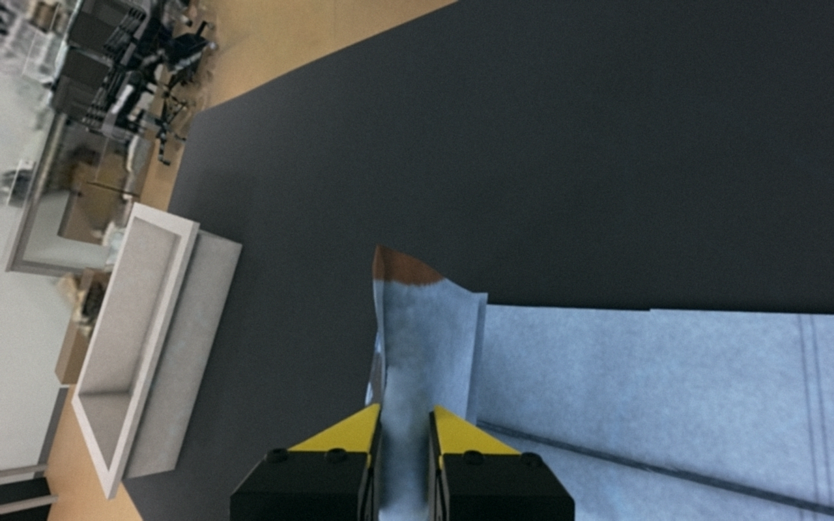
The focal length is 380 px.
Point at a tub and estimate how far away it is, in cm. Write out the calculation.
Position in the image: (149, 347)
Endpoints: (104, 494), (189, 220)
Size in pixels = sqrt((189 - 104)^2 + (494 - 220)^2) = 287 px
Physical size ≈ 35.3 cm
Distance from the camera = focal length * physical size / size in pixels = 380 * 35.3 / 287 = 46.7 cm
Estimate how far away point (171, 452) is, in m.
0.515
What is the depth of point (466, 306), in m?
0.159
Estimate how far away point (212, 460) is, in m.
0.469
